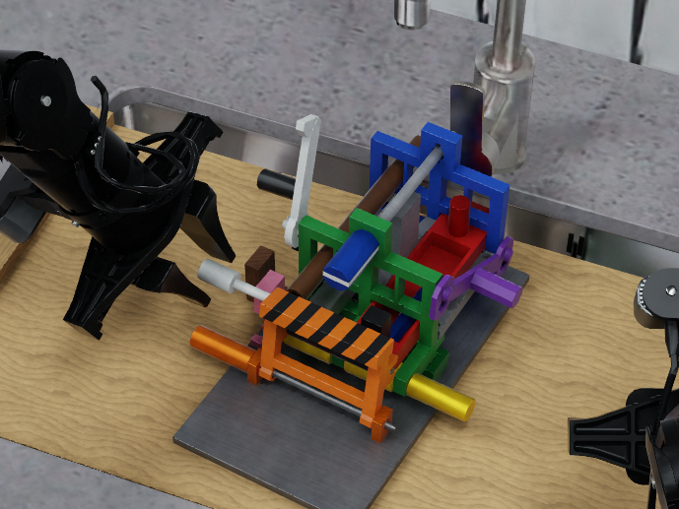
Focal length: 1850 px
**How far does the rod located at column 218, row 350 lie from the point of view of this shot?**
It's roughly 1.3m from the lens.

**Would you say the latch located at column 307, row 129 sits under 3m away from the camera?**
yes

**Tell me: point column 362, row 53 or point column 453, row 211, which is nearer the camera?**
Point column 453, row 211, it seems.

